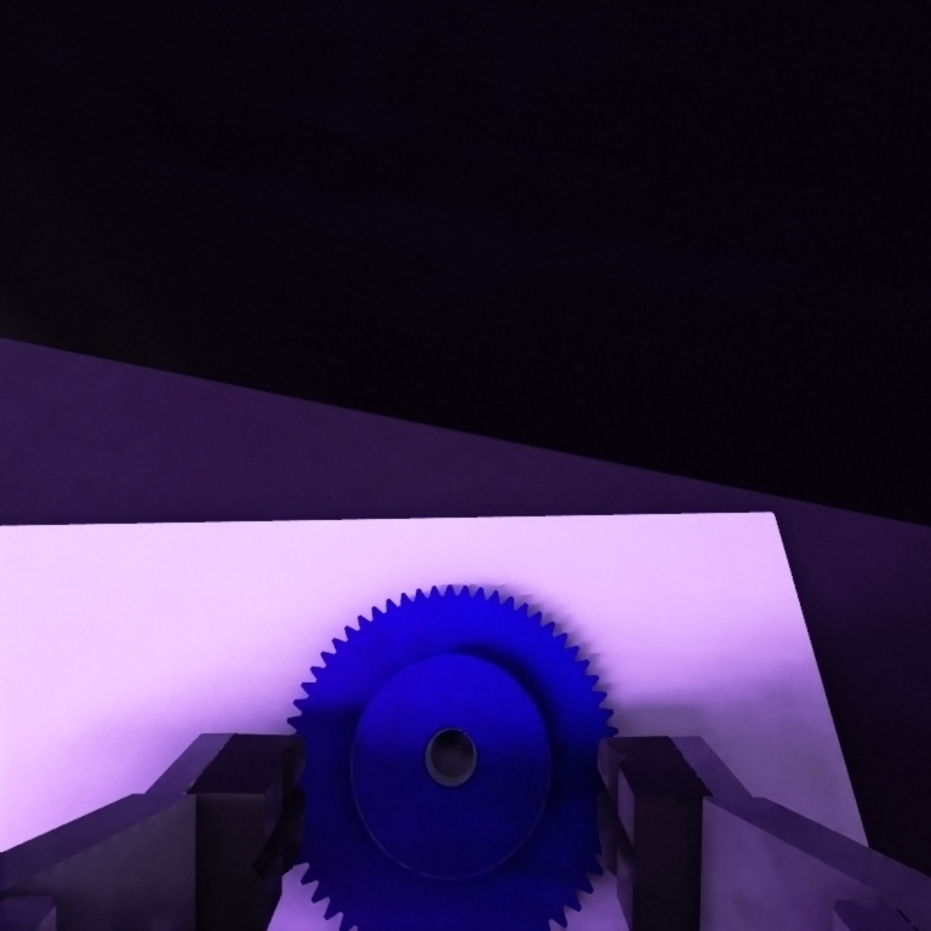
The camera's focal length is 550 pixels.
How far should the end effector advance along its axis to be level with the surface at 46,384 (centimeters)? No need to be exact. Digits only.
7
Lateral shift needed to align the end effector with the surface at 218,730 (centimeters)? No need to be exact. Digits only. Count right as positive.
-5
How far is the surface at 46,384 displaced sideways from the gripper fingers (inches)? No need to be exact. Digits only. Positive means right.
-4
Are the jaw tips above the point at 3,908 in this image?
yes
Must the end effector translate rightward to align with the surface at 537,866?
yes
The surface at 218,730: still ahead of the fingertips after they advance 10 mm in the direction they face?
yes
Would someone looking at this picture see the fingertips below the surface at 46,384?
yes
